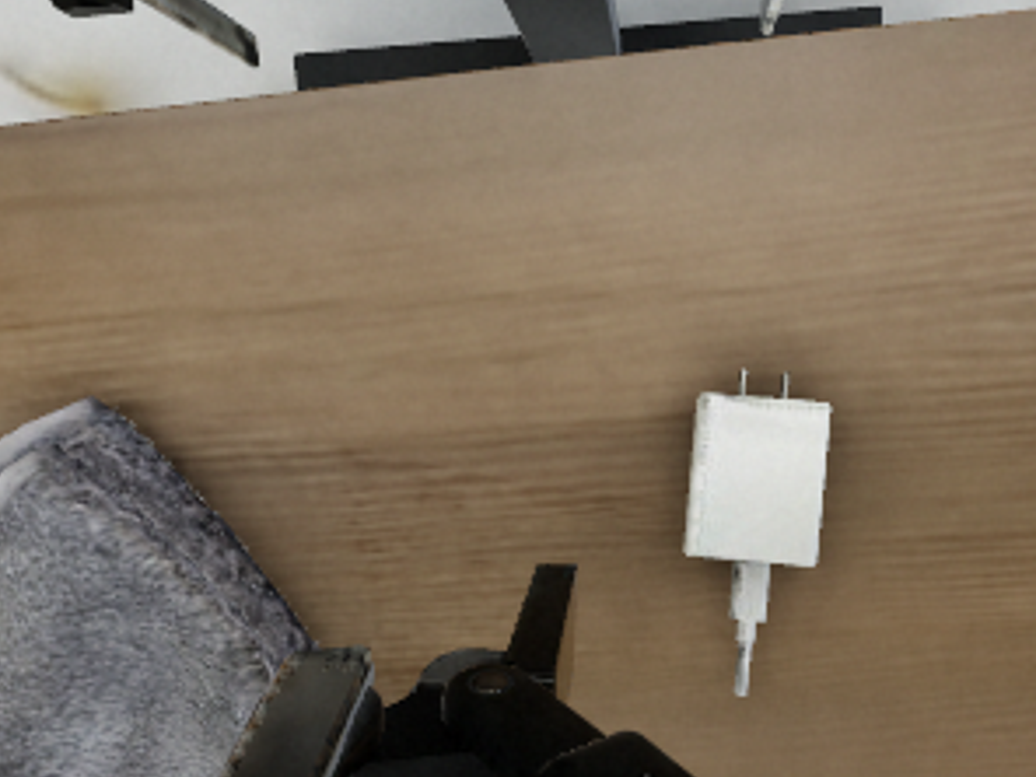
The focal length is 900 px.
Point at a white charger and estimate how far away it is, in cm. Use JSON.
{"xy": [743, 442], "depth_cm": 26.0}
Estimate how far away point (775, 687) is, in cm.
30.0
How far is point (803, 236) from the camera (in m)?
0.273
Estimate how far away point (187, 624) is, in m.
0.274
